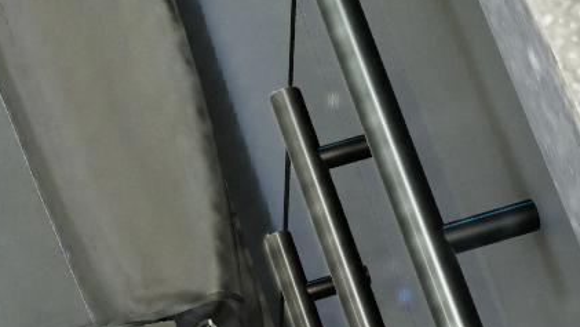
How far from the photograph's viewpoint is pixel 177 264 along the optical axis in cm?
102.4

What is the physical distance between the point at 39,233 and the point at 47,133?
62 millimetres

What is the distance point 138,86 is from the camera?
1.07 m

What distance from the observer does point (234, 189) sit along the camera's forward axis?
46.65 inches

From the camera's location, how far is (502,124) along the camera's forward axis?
50.4 centimetres

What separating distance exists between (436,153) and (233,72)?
1.452 feet

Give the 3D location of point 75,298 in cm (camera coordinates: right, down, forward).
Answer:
(-12.8, 8.1, 108.3)

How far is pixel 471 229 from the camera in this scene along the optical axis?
1.607ft

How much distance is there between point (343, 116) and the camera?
74.3cm

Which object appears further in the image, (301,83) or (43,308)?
(43,308)

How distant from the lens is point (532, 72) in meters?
0.41

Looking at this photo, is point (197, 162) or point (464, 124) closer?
point (464, 124)

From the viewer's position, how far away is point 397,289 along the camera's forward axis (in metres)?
0.73

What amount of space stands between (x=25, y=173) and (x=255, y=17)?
26.9cm

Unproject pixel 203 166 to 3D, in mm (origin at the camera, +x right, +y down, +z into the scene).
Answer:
(-50, 2, 1050)

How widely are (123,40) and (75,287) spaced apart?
0.15m

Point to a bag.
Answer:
(29, 175)
